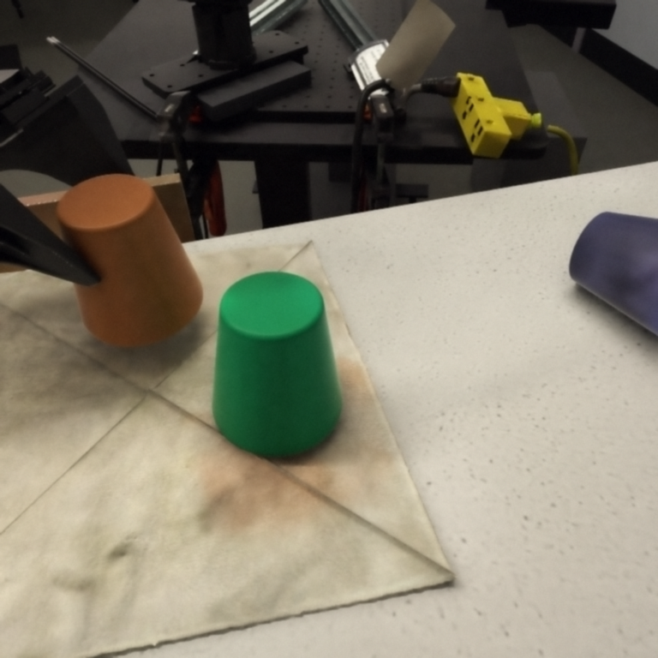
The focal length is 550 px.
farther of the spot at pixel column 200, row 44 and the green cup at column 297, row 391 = spot at pixel column 200, row 44
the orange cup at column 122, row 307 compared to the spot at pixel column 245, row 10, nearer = orange cup at column 122, row 307
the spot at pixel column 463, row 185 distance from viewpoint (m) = 2.04
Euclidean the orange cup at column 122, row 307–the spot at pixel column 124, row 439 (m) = 0.08
